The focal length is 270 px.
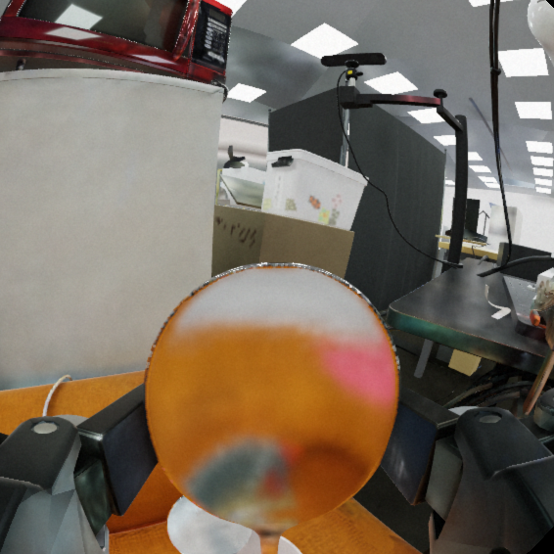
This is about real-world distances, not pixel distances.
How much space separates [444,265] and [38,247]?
86.0 cm

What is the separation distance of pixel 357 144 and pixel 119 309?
174.1 cm

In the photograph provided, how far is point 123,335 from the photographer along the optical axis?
0.41m

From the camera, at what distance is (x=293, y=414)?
66mm

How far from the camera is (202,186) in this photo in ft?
1.44

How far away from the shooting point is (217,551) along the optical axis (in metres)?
0.12

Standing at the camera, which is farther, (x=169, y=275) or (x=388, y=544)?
(x=169, y=275)

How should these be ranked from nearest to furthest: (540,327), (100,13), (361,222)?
(540,327), (100,13), (361,222)

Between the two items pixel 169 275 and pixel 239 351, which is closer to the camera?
pixel 239 351

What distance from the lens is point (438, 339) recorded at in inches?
8.40

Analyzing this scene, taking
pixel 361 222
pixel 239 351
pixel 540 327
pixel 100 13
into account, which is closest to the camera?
pixel 239 351

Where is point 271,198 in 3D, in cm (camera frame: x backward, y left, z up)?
(-112.2, 2.1, 33.7)

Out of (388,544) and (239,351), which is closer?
(239,351)

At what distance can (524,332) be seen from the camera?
0.596ft

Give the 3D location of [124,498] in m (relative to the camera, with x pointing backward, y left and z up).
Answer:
(-0.036, 0.030, -0.046)

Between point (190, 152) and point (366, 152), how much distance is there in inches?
64.51

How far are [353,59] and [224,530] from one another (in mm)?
833

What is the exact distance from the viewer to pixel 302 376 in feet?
0.21

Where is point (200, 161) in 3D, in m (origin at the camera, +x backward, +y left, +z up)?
(-0.425, 0.131, 0.199)

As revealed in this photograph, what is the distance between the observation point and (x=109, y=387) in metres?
0.30

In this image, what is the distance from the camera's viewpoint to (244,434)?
0.214ft

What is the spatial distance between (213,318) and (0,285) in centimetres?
46.8

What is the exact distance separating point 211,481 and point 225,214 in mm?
1188
